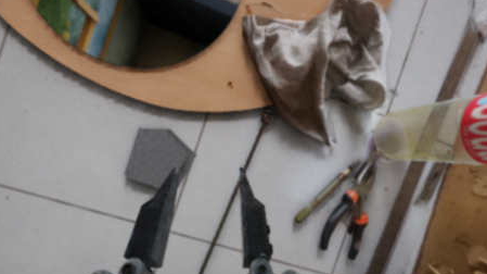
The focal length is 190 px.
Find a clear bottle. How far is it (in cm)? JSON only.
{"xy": [449, 138], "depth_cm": 22.9}
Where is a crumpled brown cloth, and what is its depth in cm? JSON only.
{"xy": [298, 49], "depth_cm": 28.9}
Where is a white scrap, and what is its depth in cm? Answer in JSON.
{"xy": [484, 15], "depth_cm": 34.6}
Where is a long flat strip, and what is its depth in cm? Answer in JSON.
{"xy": [386, 237], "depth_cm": 35.4}
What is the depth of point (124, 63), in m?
0.282
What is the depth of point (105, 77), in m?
0.283
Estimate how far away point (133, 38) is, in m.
0.282
